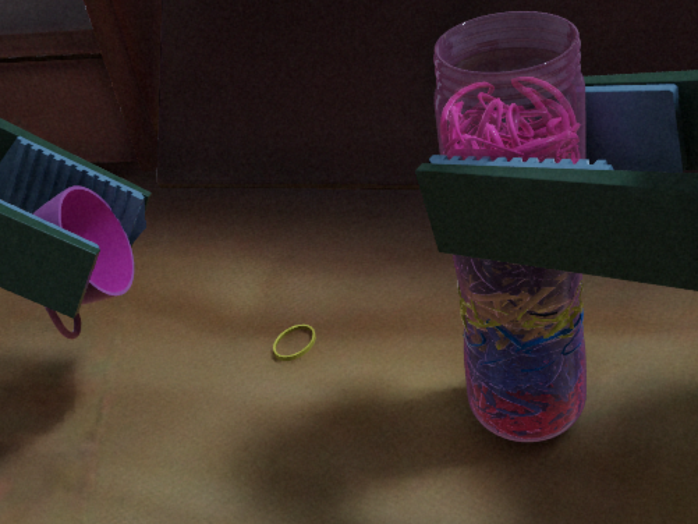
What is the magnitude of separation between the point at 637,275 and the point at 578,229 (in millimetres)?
16

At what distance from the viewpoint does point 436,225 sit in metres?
0.23

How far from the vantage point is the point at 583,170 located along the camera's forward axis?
0.639ft

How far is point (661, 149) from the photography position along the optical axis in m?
0.23

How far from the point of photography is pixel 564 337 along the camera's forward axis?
0.819 ft

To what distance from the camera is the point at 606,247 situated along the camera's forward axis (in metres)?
0.20

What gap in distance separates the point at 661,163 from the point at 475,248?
0.05 meters

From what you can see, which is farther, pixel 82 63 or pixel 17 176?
pixel 82 63

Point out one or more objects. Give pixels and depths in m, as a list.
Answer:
- plastic bottle [488,101]: 0.206 m

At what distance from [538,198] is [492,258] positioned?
0.081 ft

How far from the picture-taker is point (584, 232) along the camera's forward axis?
7.80 inches

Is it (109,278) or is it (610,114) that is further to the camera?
(109,278)

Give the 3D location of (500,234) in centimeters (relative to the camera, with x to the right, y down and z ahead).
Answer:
(3.5, -0.6, 21.4)

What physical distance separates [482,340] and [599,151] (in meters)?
0.06

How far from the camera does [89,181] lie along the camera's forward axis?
0.976ft

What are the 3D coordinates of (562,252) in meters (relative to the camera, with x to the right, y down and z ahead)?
(0.048, -0.002, 0.205)

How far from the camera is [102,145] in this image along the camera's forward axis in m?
0.45
